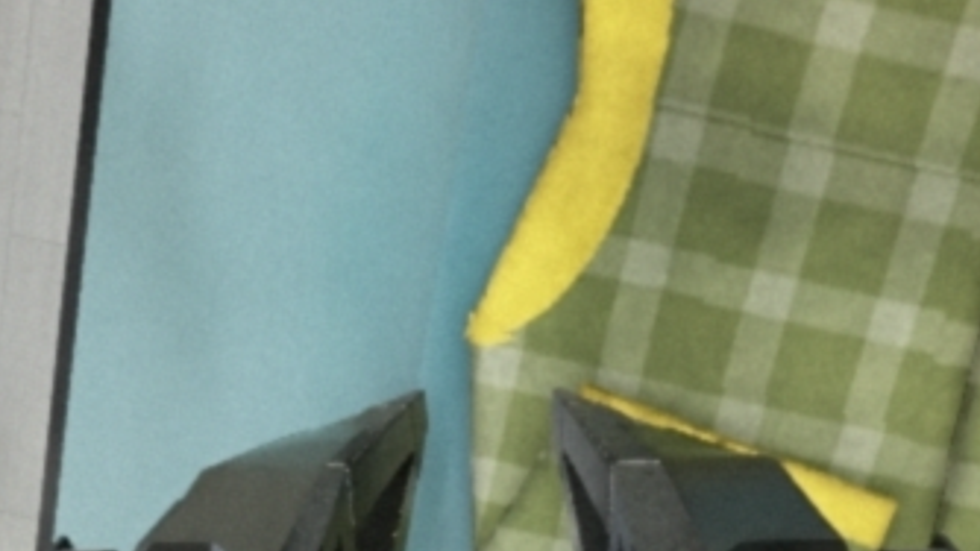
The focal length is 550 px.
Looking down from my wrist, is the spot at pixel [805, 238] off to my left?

no

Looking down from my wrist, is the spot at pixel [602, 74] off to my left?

no

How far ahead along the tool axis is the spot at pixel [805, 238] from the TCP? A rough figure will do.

Close to 4 cm.

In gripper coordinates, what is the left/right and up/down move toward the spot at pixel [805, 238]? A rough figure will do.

Aligning the claw with the spot at pixel [805, 238] in the gripper frame takes 10 cm to the right and 4 cm up.

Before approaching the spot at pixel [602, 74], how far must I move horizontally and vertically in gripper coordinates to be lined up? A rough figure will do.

Move the gripper 3 cm to the right and 8 cm up.

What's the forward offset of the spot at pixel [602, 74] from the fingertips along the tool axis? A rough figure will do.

Close to 6 cm.

